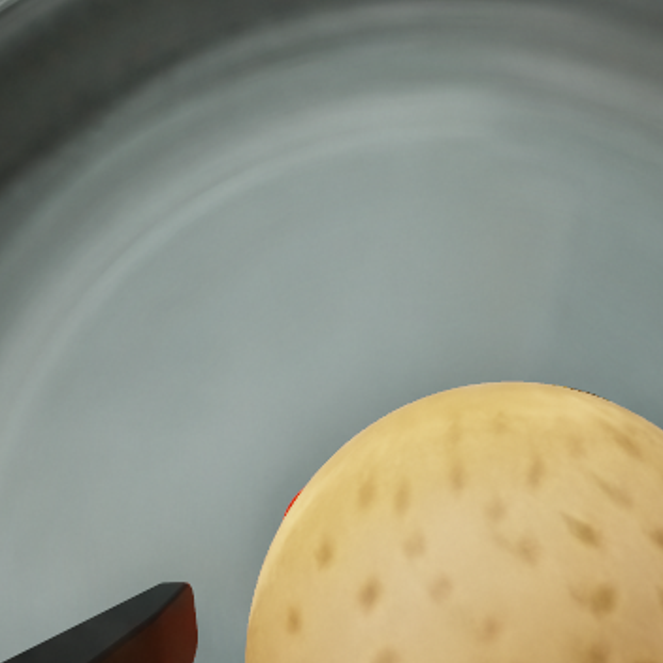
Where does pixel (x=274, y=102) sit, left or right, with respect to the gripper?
Left for pixel (x=274, y=102).
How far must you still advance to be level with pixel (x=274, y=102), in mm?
About 79 millimeters along the axis.
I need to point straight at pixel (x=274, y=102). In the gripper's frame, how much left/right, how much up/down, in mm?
It's 42 millimeters left and 77 millimeters up in the gripper's frame.
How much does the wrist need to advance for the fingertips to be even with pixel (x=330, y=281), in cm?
About 6.2 centimeters, forward only.
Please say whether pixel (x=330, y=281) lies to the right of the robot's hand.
Nope.
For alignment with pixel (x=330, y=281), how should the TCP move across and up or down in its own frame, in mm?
The alignment correction needed for pixel (x=330, y=281) in the gripper frame is 29 millimeters left and 41 millimeters up.
